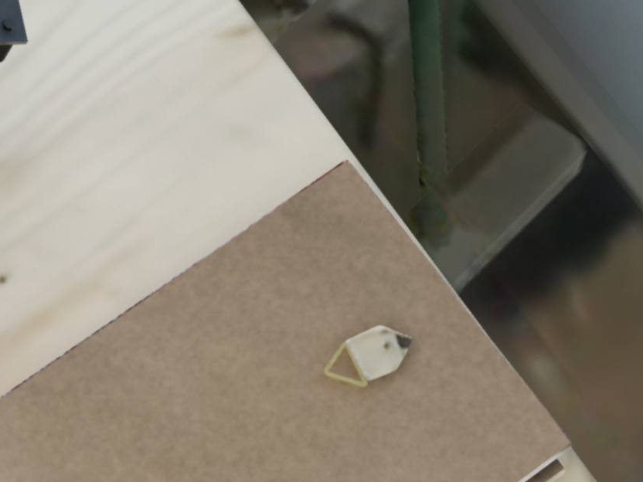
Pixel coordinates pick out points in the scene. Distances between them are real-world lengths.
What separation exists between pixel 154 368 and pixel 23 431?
49 mm

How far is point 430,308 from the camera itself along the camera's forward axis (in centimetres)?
75.6

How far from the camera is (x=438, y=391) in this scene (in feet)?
2.45

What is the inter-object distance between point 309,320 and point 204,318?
0.119 ft

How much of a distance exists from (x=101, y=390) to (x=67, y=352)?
1.9cm

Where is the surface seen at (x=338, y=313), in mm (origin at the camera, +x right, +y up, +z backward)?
(6, -25, -756)

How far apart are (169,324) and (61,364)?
0.04 meters

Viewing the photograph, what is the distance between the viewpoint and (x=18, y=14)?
683mm

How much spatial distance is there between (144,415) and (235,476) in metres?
0.04

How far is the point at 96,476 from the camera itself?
0.74 metres

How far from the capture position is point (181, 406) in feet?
2.44

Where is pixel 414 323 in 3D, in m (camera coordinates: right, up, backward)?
(0.032, -0.028, -0.755)

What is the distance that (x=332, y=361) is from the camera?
748mm

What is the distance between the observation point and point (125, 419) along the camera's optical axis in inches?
29.27

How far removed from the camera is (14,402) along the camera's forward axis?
746 millimetres

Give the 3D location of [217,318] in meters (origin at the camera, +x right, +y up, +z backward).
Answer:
(-0.036, -0.027, -0.756)

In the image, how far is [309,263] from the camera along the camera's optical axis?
0.76 meters

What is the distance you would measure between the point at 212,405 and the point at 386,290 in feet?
0.24
